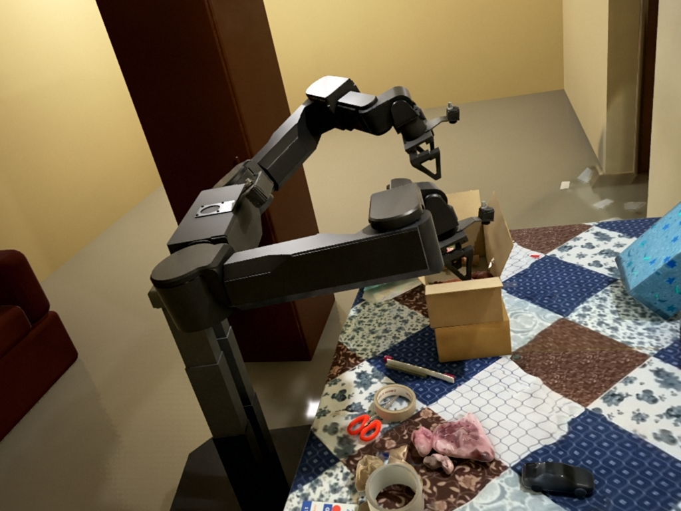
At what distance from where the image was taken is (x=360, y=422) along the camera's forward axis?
1.094m

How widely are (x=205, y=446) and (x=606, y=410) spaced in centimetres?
124.0

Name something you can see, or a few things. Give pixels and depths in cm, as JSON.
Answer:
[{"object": "brown cardboard box", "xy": [480, 339], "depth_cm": 116.3}, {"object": "pink-tipped thin stick", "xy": [388, 359], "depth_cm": 122.0}, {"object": "black toy car", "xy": [544, 480], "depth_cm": 87.5}, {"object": "scissors", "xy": [372, 425], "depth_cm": 106.6}, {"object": "packing tape roll", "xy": [396, 473], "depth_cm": 91.9}, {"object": "pink crumpled bag", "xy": [469, 430], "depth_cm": 99.6}]

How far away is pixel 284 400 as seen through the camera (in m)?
2.268

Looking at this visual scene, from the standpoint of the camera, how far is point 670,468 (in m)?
0.879

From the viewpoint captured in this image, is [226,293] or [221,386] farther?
[221,386]

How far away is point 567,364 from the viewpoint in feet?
3.680

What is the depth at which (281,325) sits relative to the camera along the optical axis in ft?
7.775

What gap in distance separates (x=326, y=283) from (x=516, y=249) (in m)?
0.848

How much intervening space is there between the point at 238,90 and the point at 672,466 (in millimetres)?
1634

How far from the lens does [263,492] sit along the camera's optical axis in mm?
1392

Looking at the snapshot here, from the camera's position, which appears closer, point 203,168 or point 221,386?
point 221,386

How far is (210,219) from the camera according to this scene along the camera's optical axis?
1.078m

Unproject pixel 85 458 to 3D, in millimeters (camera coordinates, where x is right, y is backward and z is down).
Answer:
(-990, -2203, 789)

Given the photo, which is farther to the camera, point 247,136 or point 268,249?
point 247,136

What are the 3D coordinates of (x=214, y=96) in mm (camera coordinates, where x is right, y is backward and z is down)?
(-428, -1930, -541)

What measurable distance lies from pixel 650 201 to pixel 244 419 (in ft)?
5.303

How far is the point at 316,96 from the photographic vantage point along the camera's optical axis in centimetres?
137.8
